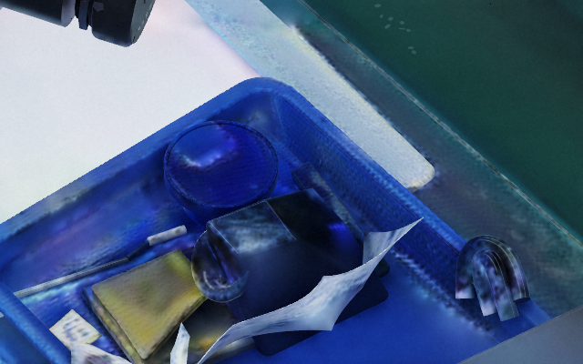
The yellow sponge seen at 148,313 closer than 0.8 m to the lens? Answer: No.
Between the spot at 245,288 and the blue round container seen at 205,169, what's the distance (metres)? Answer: As the crow flies, the spot at 245,288 to the blue round container seen at 205,169 is 0.098 m.
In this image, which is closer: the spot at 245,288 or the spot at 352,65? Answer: Measured from the camera, the closer of the spot at 245,288 and the spot at 352,65 is the spot at 245,288.
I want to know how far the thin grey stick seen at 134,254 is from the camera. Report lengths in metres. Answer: By my estimate, the thin grey stick seen at 134,254 is 1.171 m from the camera.
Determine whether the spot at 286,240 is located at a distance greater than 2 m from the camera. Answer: No.
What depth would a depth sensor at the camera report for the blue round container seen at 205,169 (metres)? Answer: The blue round container seen at 205,169 sits 1.172 m from the camera.
